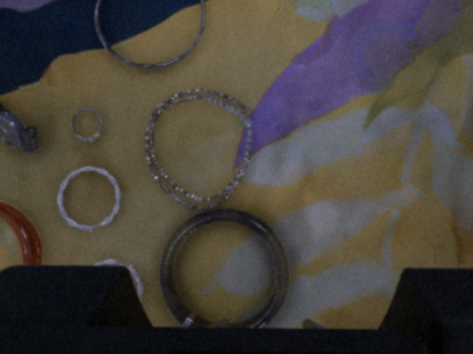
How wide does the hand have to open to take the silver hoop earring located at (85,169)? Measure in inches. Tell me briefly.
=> The width of the silver hoop earring located at (85,169) is 1.5 inches.
